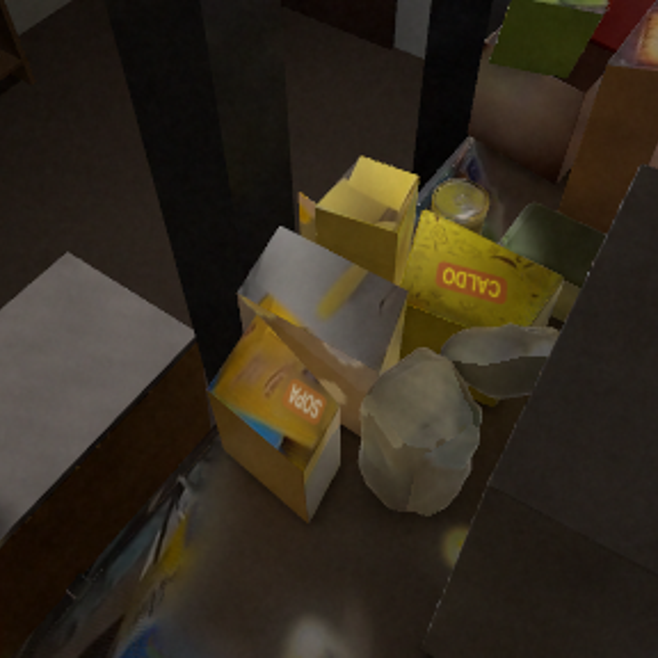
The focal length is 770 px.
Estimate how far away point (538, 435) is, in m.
0.419
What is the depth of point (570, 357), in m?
0.447
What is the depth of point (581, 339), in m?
0.454
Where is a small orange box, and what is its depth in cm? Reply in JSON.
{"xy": [291, 442], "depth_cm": 69.7}
